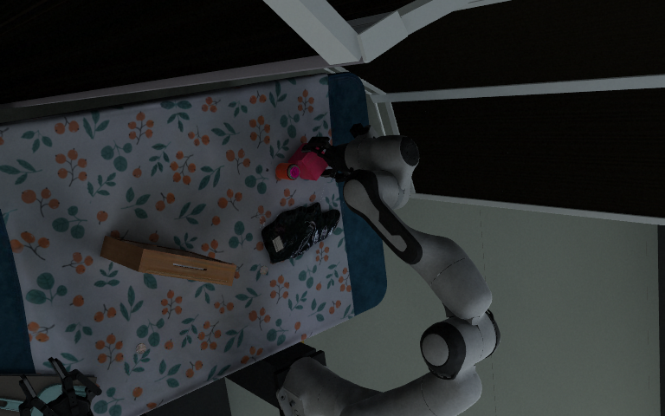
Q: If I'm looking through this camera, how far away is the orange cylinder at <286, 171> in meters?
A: 1.66 m
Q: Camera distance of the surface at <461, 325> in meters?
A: 1.35 m
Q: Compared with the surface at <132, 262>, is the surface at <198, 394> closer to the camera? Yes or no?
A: No
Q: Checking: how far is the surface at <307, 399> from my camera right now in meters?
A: 1.70 m
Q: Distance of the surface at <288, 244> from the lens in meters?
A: 1.73 m
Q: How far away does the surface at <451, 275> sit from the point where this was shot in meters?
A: 1.35 m
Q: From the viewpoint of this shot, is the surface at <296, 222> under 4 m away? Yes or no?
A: Yes
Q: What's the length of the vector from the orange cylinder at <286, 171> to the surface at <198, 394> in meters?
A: 1.03 m
